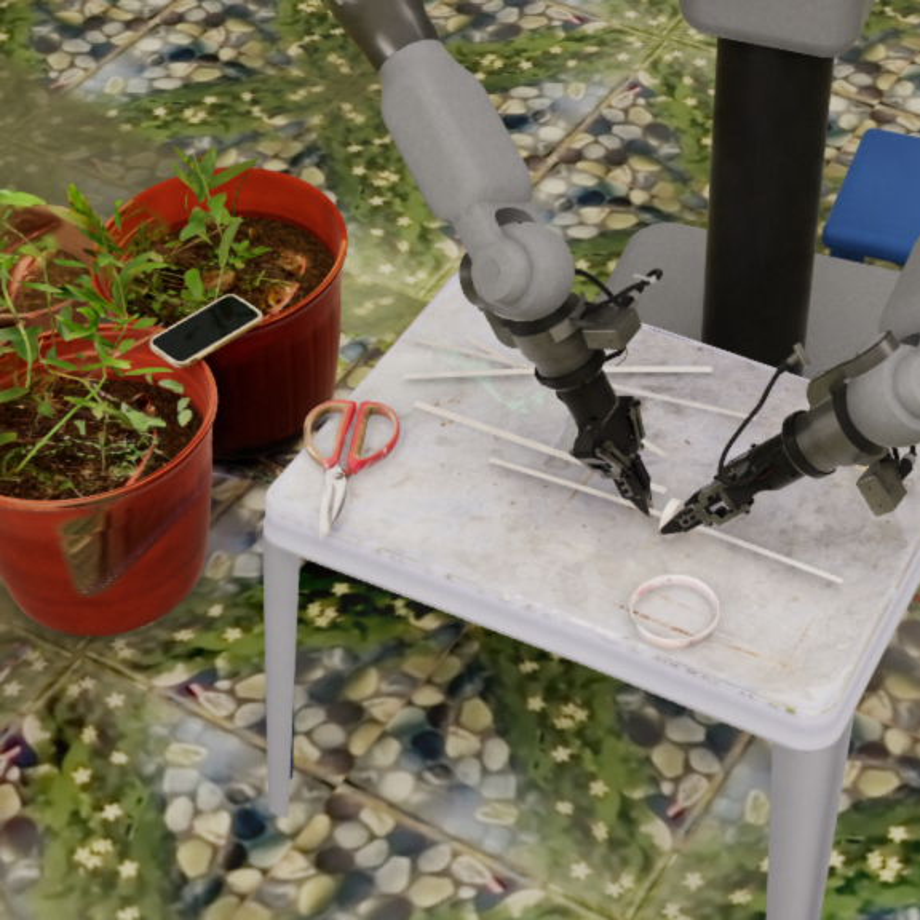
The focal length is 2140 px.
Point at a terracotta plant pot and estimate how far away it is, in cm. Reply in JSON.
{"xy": [109, 374], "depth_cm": 280.4}
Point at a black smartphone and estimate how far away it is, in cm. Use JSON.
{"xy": [197, 329], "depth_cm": 274.0}
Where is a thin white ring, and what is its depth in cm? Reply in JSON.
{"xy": [644, 633], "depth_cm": 207.8}
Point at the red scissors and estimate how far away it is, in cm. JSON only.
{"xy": [333, 494], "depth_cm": 221.1}
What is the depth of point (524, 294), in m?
2.013
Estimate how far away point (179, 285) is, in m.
2.928
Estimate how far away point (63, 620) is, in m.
2.704
